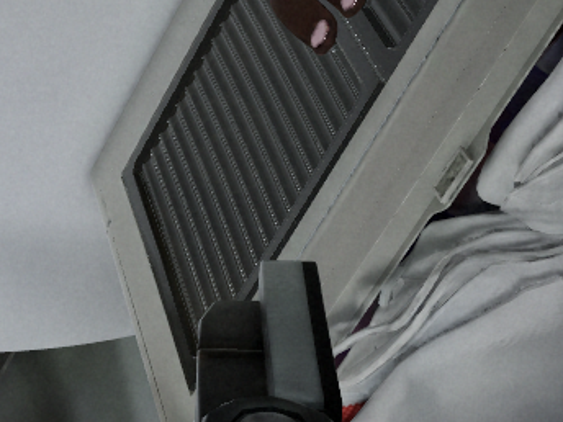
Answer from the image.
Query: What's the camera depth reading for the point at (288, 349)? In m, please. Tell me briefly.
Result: Close to 0.143 m.
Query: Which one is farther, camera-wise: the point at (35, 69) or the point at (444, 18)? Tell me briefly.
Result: The point at (35, 69), I'd say.
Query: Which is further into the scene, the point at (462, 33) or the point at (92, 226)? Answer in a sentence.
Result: The point at (92, 226) is deeper.
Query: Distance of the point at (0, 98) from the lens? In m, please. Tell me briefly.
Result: Roughly 0.890 m.
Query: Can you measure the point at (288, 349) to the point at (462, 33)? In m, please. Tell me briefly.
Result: 0.480 m or so.
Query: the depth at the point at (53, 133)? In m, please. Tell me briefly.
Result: Roughly 0.915 m from the viewpoint.
